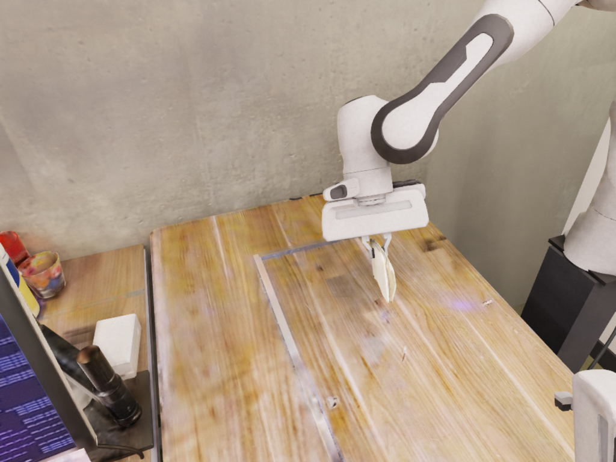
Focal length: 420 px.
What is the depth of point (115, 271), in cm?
111.8
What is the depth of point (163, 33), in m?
0.924
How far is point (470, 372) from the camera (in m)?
0.796
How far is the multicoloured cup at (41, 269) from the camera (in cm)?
100.4
